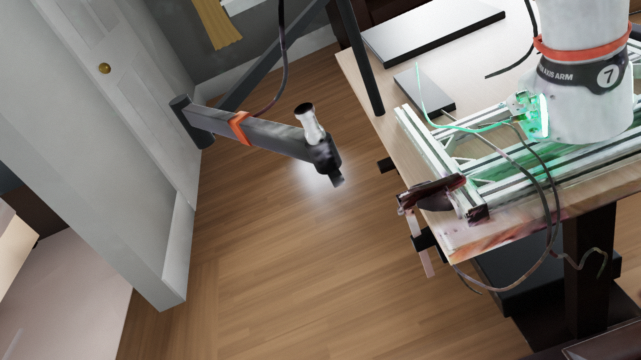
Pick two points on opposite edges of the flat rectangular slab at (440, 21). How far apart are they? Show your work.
True span ~ 40.4 cm
Edges: (370, 51), (485, 2)
Apparent span = sqrt((485 - 370)**2 + (51 - 2)**2) = 125 px
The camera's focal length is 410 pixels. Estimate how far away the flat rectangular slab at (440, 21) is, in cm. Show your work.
Distance = focal length * true span / apparent span = 410 * 40.4 / 125 = 132.5 cm
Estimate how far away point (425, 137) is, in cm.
88.4
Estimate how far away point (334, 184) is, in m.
0.326
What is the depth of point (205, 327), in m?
1.717
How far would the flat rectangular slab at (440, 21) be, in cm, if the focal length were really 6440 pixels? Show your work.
Distance = focal length * true span / apparent span = 6440 * 40.4 / 125 = 2081.4 cm
